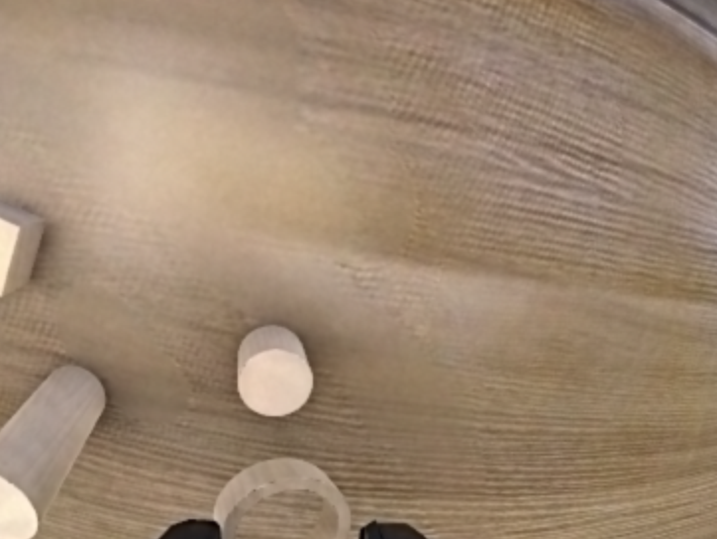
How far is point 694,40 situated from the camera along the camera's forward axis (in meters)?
0.24

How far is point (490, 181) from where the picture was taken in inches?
8.80

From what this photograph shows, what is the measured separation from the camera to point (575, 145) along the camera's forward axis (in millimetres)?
231

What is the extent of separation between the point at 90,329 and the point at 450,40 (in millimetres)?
206

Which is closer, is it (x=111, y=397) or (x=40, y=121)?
(x=40, y=121)

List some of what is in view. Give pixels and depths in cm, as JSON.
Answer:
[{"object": "light wooden cube", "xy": [2, 262], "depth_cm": 15.5}, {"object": "short light wooden cylinder", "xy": [286, 365], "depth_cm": 18.6}, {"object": "light wooden ring", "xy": [282, 476], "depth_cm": 13.8}, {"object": "tall light wooden cylinder", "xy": [10, 514], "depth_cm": 11.3}]

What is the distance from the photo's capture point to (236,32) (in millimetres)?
185

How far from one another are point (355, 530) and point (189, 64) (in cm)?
24.3

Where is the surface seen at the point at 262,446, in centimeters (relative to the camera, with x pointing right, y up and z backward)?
(-4.3, -8.5, -22.4)

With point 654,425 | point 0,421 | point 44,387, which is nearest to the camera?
point 44,387

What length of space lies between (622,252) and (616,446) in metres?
0.13

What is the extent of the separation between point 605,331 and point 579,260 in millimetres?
48

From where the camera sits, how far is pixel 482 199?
0.735 feet

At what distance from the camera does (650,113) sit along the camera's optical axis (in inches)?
9.47

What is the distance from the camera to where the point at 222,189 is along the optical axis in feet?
0.65

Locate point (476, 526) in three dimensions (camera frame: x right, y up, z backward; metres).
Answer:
(0.073, -0.151, -0.265)

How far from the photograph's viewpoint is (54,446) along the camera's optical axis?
0.464ft

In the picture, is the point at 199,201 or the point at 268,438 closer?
the point at 199,201
